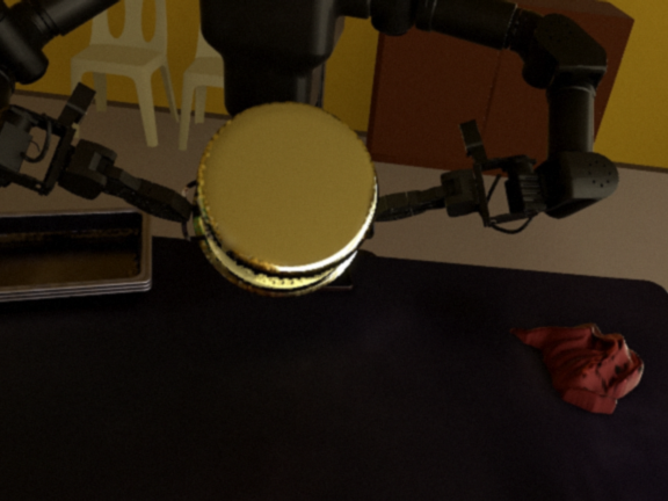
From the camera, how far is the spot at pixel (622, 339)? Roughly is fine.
1.03 m.
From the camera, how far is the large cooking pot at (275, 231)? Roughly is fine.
0.83 m.
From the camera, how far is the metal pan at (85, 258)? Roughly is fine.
1.19 m.
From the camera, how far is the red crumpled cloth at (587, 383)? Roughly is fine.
0.98 m.
